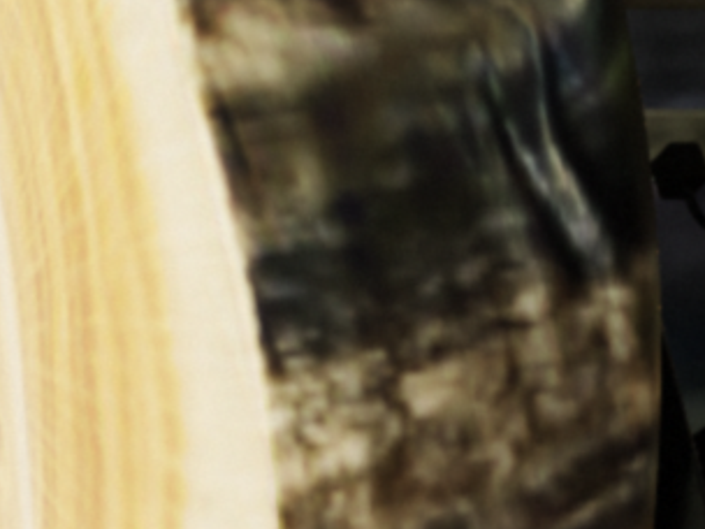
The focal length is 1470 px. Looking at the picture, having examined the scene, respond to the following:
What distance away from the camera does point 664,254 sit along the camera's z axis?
1.021 m

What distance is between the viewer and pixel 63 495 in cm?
22.4

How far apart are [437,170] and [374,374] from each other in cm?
2.8

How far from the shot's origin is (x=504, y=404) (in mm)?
197

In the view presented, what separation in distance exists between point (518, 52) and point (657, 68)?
0.609 metres

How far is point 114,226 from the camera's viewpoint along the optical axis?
0.672 feet

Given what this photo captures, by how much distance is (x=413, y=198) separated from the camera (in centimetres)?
19.2

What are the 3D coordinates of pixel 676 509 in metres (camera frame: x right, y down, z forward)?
(0.050, 0.038, 0.229)

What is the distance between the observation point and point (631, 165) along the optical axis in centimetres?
20.9

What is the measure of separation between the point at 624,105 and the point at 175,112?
0.063 m

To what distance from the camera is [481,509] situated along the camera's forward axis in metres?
0.197

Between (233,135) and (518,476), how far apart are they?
0.195 feet

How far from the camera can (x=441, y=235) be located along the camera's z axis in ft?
0.635

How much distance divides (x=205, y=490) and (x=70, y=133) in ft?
0.192

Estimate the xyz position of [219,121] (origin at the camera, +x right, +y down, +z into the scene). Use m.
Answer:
(-0.017, -0.018, 0.189)

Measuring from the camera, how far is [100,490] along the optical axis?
212mm

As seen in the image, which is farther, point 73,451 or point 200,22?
point 73,451

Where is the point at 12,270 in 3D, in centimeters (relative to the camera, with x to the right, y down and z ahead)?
(-5.9, 0.1, 25.2)
